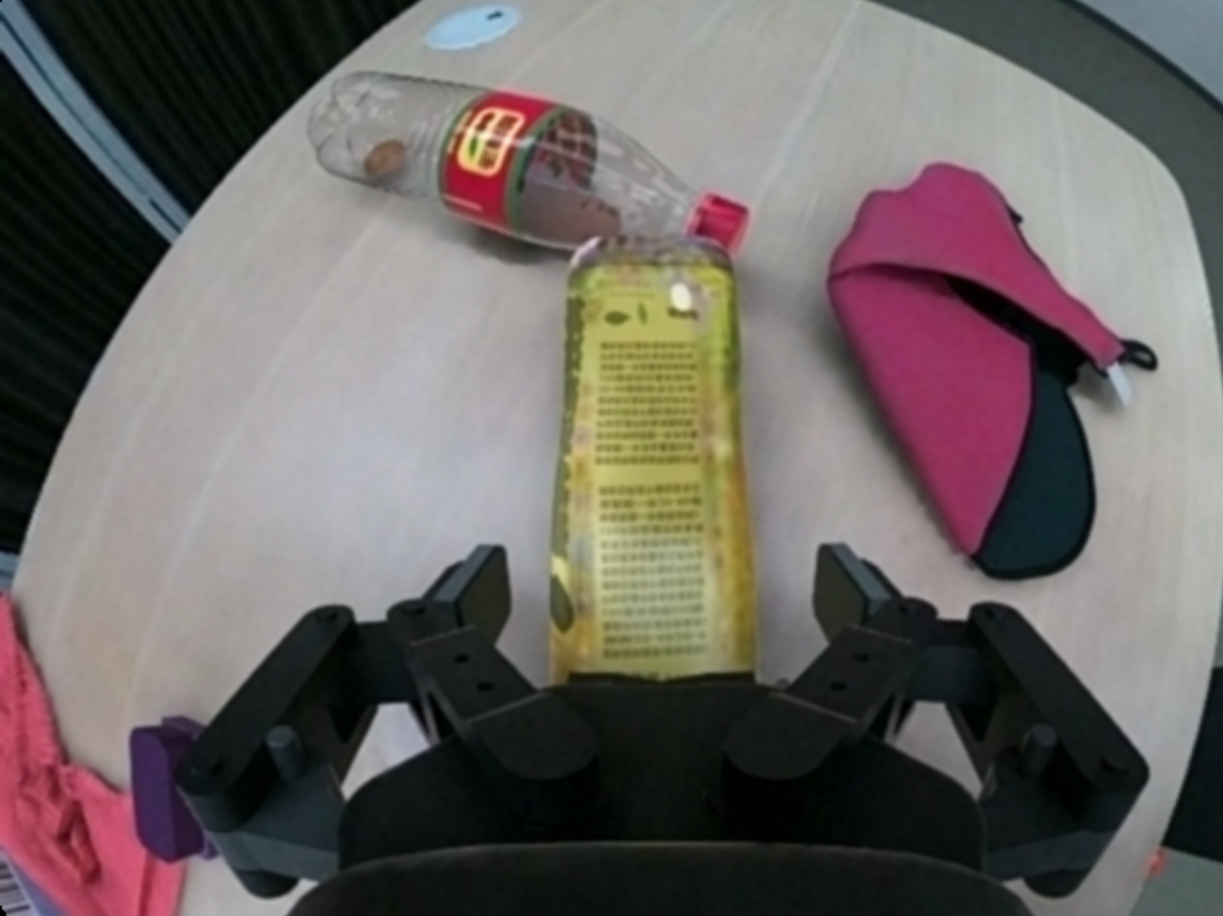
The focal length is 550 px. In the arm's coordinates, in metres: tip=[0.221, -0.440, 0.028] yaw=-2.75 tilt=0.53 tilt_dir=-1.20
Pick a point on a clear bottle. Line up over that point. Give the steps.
Clear bottle: at (567, 182)
Spot straight below the gripper: (660, 582)
Error right in the picture ≈ -0.034 m
Error up in the picture ≈ 0.140 m
Picture right, in the arm's axes = (cos(yaw), sin(yaw)) = (cos(-2.75), sin(-2.75)) = (-0.924, -0.382)
Picture up, in the arm's axes = (-sin(yaw), cos(yaw)) = (0.382, -0.924)
Move = error right × picture right + error up × picture up = -0.034 × (-0.924, -0.382) + 0.140 × (0.382, -0.924) = (0.085, -0.116) m
New position = tip + move = (0.221, -0.440) + (0.085, -0.116) = (0.306, -0.556) m
Length of the move = √(0.085² + (-0.116)²) = 0.144 m
Lined up before moving (within 0.02 m)? 0.144 ≥ 0.02, so no
